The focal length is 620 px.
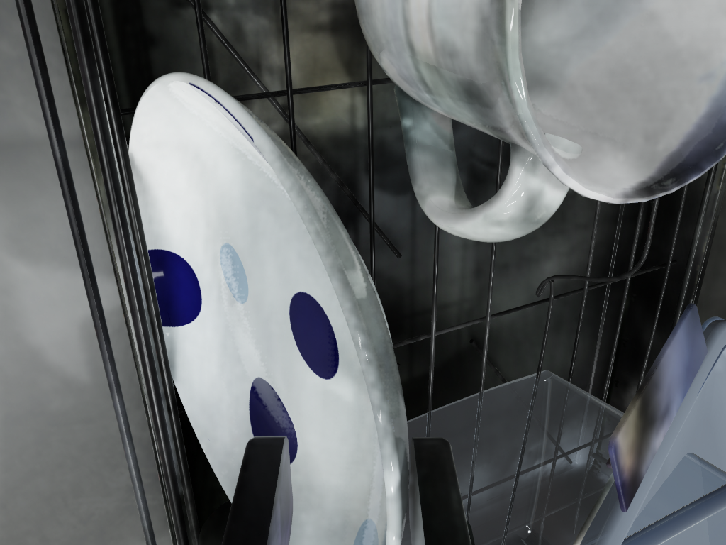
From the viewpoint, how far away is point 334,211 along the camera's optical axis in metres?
0.118

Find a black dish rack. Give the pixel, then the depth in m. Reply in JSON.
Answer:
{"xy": [101, 72], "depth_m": 0.168}

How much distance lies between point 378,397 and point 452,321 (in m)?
0.220

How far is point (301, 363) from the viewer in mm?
165

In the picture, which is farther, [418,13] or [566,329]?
[566,329]

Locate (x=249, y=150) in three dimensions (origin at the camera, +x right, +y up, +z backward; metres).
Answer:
(-0.027, 0.029, -0.146)

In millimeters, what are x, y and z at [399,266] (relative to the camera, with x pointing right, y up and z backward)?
(17, 3, -292)

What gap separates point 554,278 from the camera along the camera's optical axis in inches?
10.94

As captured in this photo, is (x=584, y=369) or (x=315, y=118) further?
(x=584, y=369)

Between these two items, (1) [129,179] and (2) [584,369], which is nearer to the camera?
(1) [129,179]

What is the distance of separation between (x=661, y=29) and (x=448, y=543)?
0.151 meters

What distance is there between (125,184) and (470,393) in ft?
0.752

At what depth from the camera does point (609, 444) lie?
0.607 feet

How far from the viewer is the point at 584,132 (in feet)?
0.551

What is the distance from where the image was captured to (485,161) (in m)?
0.289

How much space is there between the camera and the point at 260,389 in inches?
7.76

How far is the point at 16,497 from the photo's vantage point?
261mm

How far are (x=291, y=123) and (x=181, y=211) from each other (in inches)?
1.77
